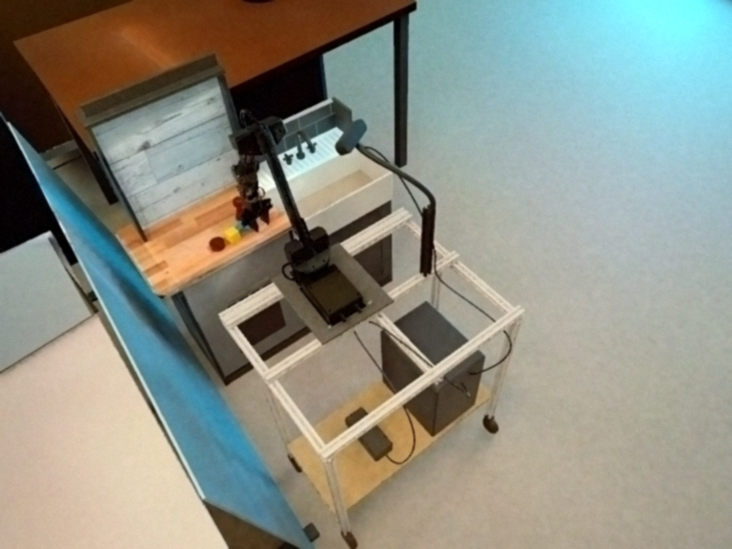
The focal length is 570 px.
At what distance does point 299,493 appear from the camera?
162.1 cm

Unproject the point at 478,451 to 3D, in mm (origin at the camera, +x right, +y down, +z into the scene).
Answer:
(332, 520, 1675)

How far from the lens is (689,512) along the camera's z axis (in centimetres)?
154.3

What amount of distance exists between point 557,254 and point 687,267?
460 millimetres

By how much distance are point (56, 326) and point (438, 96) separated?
85.61 inches

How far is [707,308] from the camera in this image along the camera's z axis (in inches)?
77.04

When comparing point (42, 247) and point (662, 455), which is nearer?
point (42, 247)

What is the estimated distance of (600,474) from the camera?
1.618 metres

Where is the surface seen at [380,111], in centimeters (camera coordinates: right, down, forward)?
(7.2, -79.2, 276.3)

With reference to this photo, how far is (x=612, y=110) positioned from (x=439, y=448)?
1.884m

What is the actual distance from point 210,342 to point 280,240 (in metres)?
0.373

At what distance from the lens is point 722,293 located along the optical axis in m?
1.994

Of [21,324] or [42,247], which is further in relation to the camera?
[42,247]

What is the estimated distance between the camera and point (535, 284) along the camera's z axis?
6.742ft

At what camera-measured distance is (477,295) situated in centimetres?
203.4

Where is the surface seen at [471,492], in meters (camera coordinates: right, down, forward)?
(0.296, 0.612, 1.602)

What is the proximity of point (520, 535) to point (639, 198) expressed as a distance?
144.7 centimetres

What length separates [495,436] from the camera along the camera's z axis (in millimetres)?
1703

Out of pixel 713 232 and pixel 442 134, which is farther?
pixel 442 134

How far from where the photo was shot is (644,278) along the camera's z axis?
2049 millimetres

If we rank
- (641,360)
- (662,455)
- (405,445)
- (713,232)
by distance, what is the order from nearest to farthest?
(405,445)
(662,455)
(641,360)
(713,232)

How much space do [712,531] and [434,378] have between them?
970 mm

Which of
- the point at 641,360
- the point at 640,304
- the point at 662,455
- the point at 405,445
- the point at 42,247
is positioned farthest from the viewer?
the point at 640,304
